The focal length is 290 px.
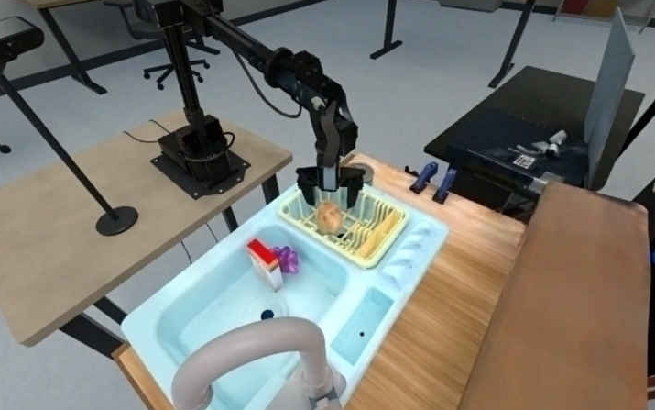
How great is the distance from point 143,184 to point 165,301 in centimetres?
42.6

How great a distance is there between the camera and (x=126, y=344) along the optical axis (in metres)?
0.422

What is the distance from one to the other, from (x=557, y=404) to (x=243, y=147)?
29.86 inches

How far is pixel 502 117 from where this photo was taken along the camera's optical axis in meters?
0.910

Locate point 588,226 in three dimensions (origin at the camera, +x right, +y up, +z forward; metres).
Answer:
(0.381, -0.031, 0.414)

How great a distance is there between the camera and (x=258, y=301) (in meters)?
0.424

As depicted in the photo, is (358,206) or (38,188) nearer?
(358,206)

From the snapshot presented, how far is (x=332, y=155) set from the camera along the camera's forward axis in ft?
1.121

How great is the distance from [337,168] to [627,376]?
367 millimetres

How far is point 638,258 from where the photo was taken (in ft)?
1.229

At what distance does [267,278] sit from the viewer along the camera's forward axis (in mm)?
426

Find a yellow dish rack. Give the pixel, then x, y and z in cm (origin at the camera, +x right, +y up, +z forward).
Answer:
(373, 244), at (7.2, -6.2, 45.2)

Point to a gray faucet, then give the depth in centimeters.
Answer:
[267,335], 15.5 centimeters

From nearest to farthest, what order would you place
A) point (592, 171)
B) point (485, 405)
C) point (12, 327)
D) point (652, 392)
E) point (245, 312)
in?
point (485, 405), point (245, 312), point (12, 327), point (592, 171), point (652, 392)

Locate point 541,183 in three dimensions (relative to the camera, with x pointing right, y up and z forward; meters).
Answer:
(0.522, 0.052, 0.692)

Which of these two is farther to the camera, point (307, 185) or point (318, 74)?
point (307, 185)

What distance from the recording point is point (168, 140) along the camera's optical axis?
697 millimetres

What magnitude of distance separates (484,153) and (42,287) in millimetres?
999

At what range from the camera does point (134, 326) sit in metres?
0.343
